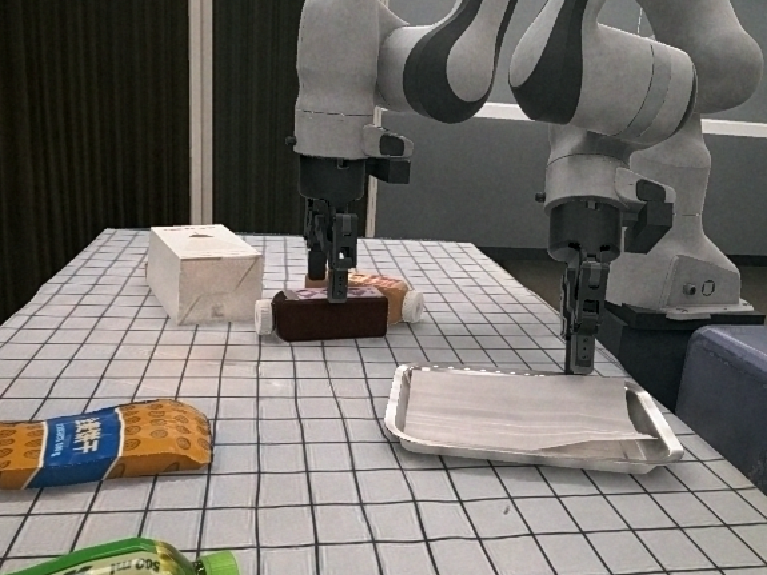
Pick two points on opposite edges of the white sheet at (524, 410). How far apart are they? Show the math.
Actual size ≈ 21.3 cm
Edges: (408, 407), (628, 414)
Size in pixels = √((628 − 408)² + (414 − 407)²) = 220 px
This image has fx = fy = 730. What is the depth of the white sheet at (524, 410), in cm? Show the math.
Depth = focal length × actual size ÷ size in pixels = 730 × 21.3 ÷ 220 = 70.7 cm
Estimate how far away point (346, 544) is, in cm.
48.4
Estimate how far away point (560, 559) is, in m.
0.486
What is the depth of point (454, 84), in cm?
74.0
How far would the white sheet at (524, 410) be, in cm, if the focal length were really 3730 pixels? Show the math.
Depth = focal length × actual size ÷ size in pixels = 3730 × 21.3 ÷ 220 = 361.1 cm
